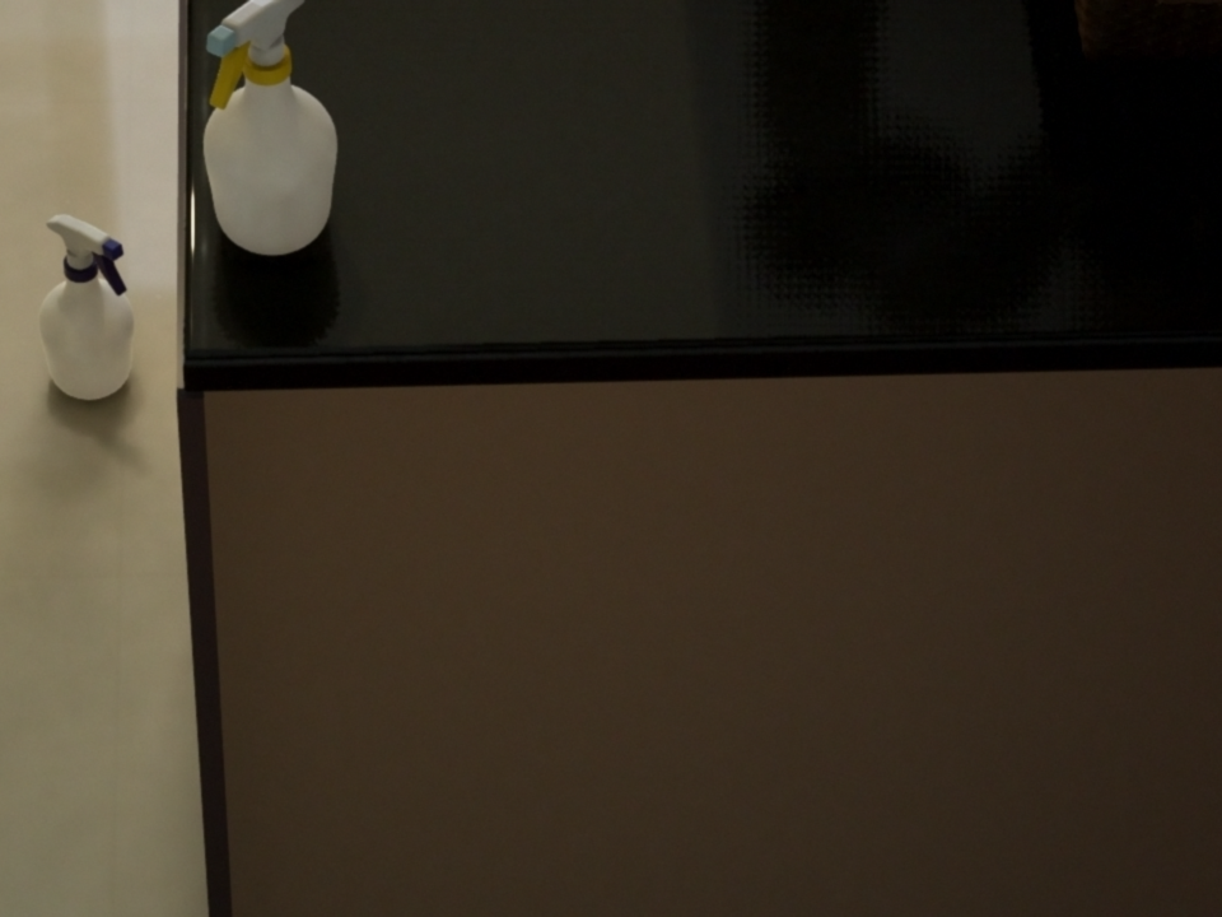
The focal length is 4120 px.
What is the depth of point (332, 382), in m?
2.689
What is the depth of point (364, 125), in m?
2.807
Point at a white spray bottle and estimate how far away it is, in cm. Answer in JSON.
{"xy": [259, 145], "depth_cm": 265.1}
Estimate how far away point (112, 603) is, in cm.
363.3
